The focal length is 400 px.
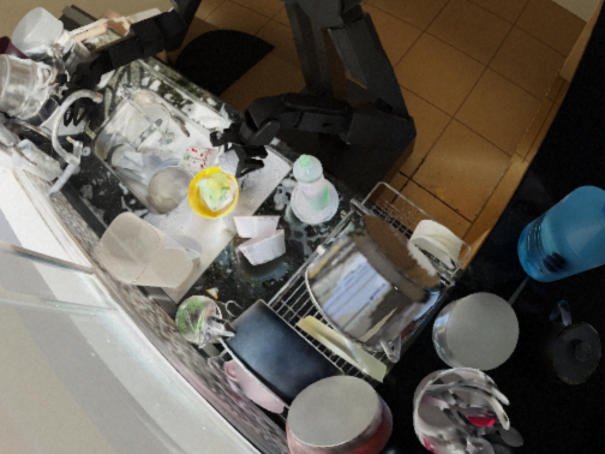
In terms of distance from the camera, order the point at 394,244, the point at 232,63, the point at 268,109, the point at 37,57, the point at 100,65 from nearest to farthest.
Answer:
the point at 394,244, the point at 268,109, the point at 100,65, the point at 37,57, the point at 232,63

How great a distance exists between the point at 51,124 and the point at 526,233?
4.669 ft

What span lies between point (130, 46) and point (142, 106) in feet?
1.055

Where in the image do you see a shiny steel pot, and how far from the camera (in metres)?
(364, 262), 0.622 metres

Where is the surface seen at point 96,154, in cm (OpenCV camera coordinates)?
(-71.7, -25.0, 124.4)

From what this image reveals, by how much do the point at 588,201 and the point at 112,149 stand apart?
139.5cm

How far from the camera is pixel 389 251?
0.637m

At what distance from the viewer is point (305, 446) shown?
539 millimetres

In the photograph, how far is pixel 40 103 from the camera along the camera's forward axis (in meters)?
1.046

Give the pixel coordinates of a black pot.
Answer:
[258, 351]

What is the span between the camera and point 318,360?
2.204 feet

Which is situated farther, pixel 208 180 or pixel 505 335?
pixel 208 180

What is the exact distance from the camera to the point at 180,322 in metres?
0.880

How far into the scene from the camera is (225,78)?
7.640 ft

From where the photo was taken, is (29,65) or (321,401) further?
(29,65)

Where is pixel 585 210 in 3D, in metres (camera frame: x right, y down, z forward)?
(0.523, -0.022, 0.609)

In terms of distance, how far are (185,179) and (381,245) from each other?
0.774 metres

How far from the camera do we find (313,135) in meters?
1.856

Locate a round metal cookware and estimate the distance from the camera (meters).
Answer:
[341, 437], 0.530 meters

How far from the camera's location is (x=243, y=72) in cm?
231.8

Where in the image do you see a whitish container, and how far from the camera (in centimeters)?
(33, 31), 105.0 centimeters
